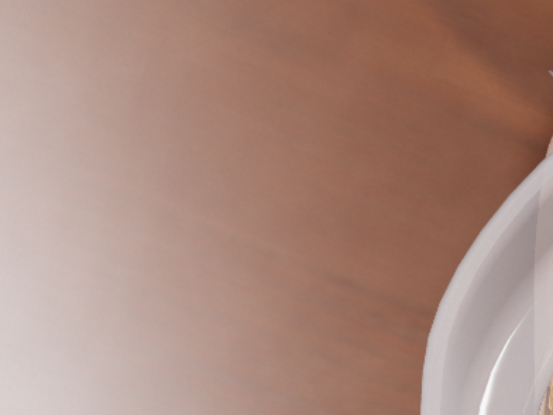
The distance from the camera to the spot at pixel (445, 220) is 19.3 centimetres.
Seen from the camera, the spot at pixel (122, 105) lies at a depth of 18.8 centimetres.
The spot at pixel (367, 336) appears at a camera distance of 20.2 centimetres.
